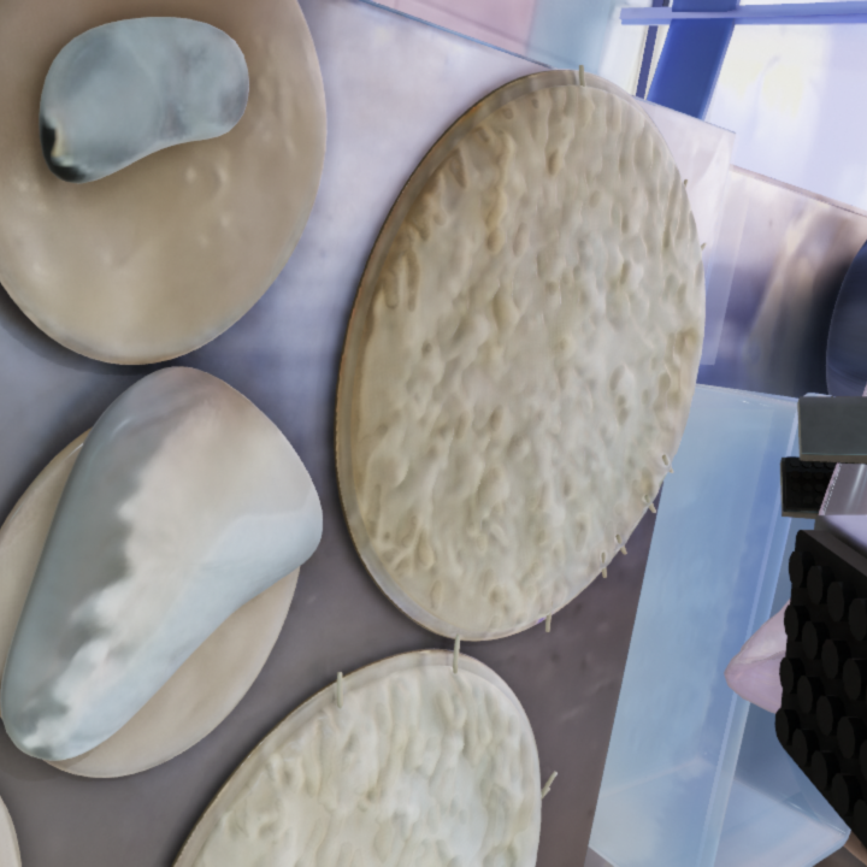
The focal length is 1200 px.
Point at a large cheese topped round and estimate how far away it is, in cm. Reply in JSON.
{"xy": [469, 300], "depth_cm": 54.0}
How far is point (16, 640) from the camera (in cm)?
41.3
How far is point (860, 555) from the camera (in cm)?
9.6
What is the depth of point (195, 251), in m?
0.43
